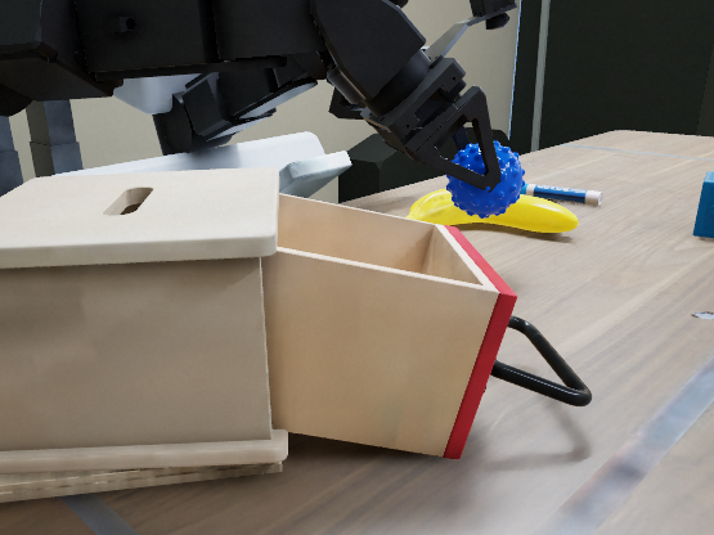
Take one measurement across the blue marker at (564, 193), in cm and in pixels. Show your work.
True size ≈ 8.7 cm
Opposite edges: (526, 189), (602, 198)
Size in pixels = √((602 - 526)² + (198 - 189)²) = 77 px
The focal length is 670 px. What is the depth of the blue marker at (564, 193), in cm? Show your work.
Distance from the camera = focal length · true size / size in pixels = 670 · 8.7 / 77 = 75.7 cm
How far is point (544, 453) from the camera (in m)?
0.337
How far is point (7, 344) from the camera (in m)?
0.297
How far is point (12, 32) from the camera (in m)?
0.474
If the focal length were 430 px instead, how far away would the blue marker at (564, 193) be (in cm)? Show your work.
Distance from the camera = focal length · true size / size in pixels = 430 · 8.7 / 77 = 48.6 cm
